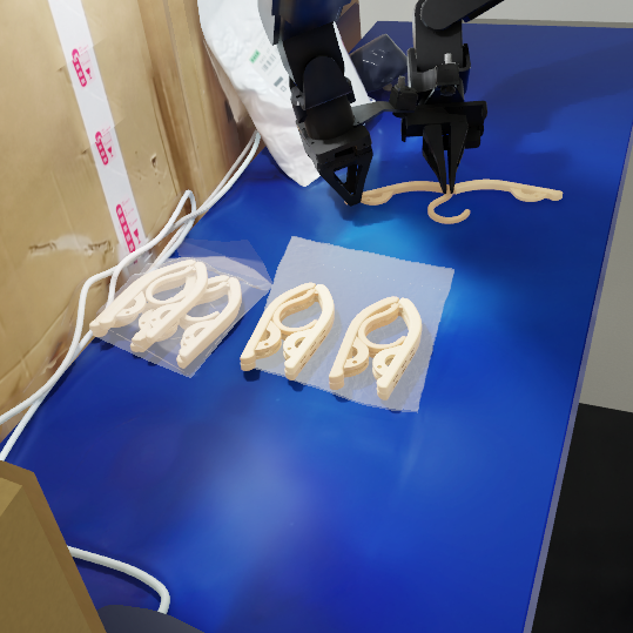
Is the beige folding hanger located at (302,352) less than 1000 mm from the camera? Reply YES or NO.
YES
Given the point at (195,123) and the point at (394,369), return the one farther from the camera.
point at (195,123)
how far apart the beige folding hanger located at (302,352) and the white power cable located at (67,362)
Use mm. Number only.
235
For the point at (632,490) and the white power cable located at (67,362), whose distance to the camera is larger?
point at (632,490)
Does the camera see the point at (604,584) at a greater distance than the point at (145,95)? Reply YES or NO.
YES
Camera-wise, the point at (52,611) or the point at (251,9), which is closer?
point at (52,611)
